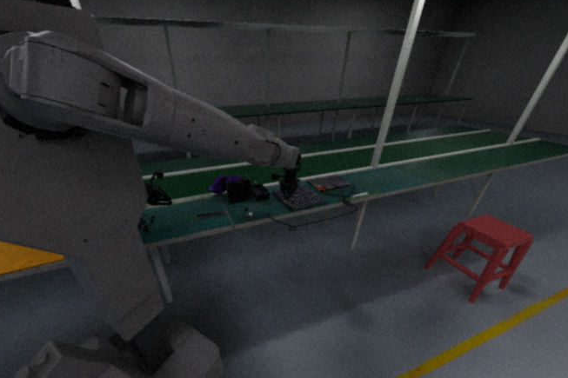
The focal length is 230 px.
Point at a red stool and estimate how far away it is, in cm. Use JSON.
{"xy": [522, 241], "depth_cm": 136.9}
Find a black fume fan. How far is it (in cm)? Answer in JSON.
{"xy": [243, 191], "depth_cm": 119.3}
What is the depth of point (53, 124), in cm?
41.4
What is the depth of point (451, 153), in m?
1.802
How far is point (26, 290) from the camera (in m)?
1.651
